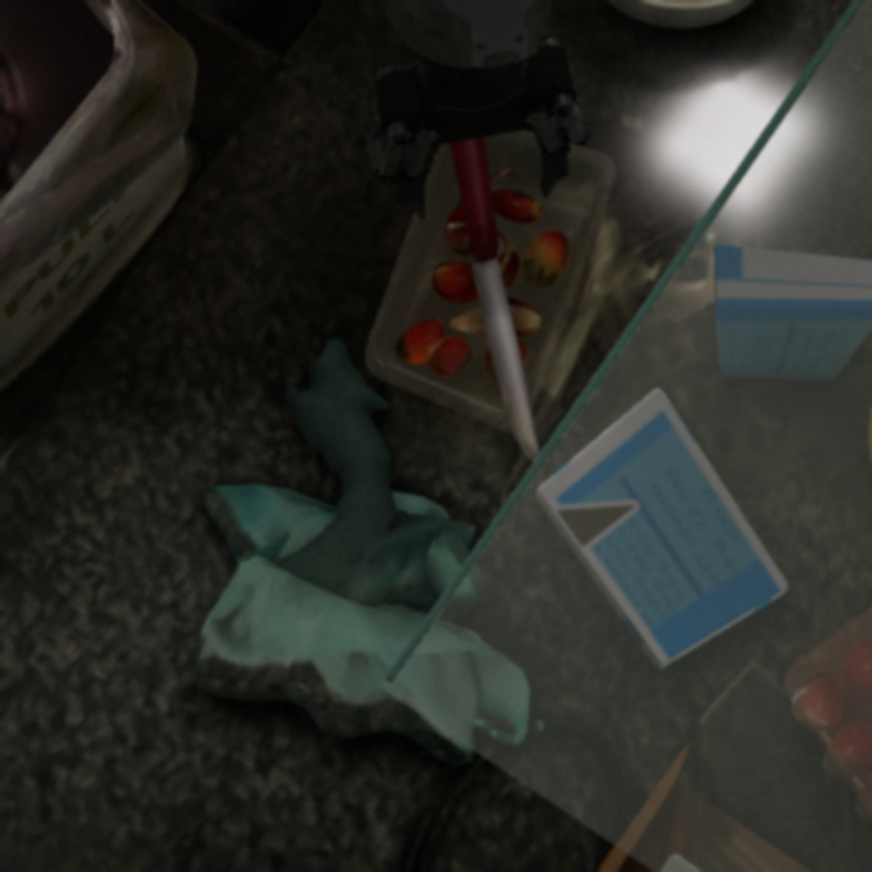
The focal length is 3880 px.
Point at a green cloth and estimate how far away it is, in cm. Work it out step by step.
Position in the image: (333, 634)
Edges: (331, 735), (355, 369)
Size in pixels = √((355 - 331)² + (735 - 369)²) = 367 px
Actual size ≈ 18.6 cm
Distance from the camera = focal length × actual size / size in pixels = 3880 × 18.6 / 367 = 196.6 cm
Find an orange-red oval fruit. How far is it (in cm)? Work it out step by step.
Position in the image: (544, 251)
Edges: (545, 232), (545, 286)
Size in pixels = 286 - 232 = 54 px
Actual size ≈ 2.9 cm
Distance from the camera = focal length × actual size / size in pixels = 3880 × 2.9 / 54 = 208.4 cm
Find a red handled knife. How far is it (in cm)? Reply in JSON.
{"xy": [482, 242], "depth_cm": 192.9}
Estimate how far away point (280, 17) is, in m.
2.753
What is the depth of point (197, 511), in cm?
193.3
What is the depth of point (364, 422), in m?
1.926
